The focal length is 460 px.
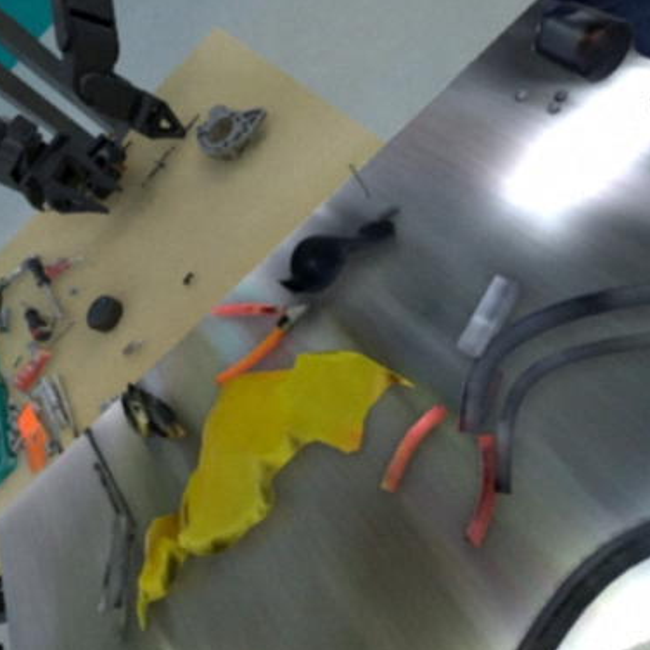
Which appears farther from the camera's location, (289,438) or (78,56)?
(78,56)

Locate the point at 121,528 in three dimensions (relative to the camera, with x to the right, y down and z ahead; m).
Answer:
(-0.239, 0.234, 0.543)

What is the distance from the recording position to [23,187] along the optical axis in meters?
0.58

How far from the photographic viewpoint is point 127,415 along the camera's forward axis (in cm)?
57.8

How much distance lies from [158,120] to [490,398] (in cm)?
70.0

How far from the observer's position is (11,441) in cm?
73.8

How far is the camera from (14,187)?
2.053 ft

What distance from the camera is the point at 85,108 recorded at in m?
1.11

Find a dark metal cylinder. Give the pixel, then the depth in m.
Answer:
(581,42), 0.438 m

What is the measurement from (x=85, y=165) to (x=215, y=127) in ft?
0.78

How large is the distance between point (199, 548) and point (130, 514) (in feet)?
0.44

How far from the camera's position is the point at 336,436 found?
0.46 meters

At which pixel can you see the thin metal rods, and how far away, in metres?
(123,607), 0.506 metres

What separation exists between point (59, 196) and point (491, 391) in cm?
58.9

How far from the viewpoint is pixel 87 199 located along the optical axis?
2.020 feet

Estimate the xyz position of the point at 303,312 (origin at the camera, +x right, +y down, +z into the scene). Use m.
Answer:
(-0.028, -0.017, 0.525)

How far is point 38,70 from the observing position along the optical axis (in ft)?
3.30

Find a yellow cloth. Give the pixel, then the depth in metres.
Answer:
(237, 452), 0.481 metres
